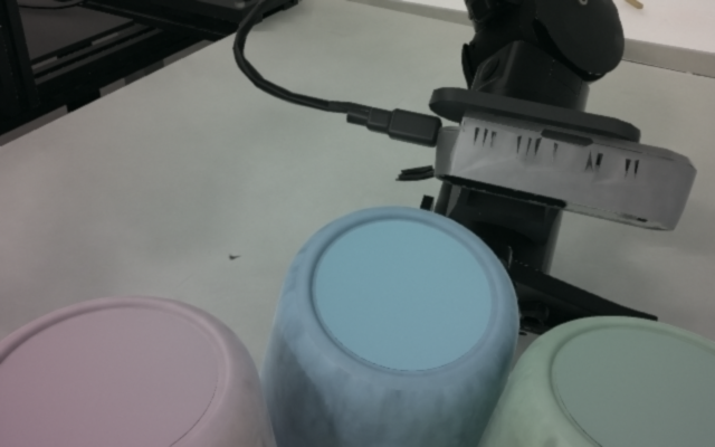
> I'd like the distance from the camera to the spot at pixel <477, 202>. Measure in centimetres. Return JSON.
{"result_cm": 28.5}
> The spot at pixel <416, 31> — depth (centimetres)? Return JSON.
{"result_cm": 71.7}
> Which of the spot at pixel <327, 293> and the spot at pixel <274, 135> is at the greater distance from the camera? Return JSON.
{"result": "spot at pixel <274, 135>"}
> How far from the camera would you say the spot at pixel <343, 446> is (centimetres)? Return JSON.
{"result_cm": 15.7}
